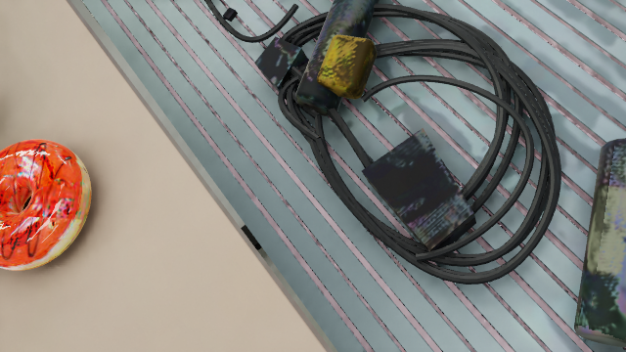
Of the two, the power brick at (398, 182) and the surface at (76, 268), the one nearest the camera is the surface at (76, 268).
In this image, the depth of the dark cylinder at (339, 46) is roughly 21 in.
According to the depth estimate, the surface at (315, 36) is 23 in from the camera.
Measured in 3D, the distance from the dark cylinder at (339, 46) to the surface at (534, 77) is 6 in.
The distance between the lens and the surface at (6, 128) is 19 in.
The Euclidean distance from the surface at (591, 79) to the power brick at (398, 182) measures 7 in.
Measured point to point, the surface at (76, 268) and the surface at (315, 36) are 12 in apart.
